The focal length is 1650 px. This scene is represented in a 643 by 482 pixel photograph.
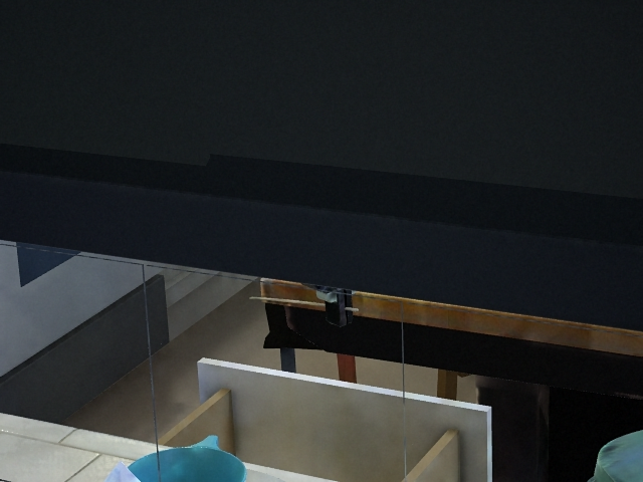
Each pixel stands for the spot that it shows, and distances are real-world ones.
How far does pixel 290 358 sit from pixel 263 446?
30.3cm

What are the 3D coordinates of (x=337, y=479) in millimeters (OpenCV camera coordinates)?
(17, 258, 1782)

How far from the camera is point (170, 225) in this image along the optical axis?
2.054 feet

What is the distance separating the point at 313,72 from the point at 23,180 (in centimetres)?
14.0

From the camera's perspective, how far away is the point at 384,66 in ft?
1.857

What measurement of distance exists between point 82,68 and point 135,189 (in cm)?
5.0

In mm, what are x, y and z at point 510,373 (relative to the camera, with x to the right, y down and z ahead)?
(218, 152, 1897)

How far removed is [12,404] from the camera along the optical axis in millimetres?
3381

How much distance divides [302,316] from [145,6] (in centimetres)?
140.7

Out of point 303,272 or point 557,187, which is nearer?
point 557,187

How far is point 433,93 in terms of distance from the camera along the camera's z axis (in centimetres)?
56.1

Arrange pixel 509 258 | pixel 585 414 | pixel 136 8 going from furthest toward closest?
pixel 585 414, pixel 136 8, pixel 509 258

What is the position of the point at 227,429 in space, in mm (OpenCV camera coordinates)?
(-103, 207, 1810)

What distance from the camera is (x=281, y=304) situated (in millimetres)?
2001

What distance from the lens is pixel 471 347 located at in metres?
1.908

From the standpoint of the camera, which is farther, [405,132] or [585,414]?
[585,414]

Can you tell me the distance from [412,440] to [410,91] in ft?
3.896

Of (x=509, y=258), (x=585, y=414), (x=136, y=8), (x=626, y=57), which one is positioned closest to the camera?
(x=626, y=57)

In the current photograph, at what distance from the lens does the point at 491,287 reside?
57.3 centimetres

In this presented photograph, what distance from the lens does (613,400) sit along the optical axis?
2.165m

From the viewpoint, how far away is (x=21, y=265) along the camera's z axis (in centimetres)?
334.3

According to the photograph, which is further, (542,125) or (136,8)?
(136,8)
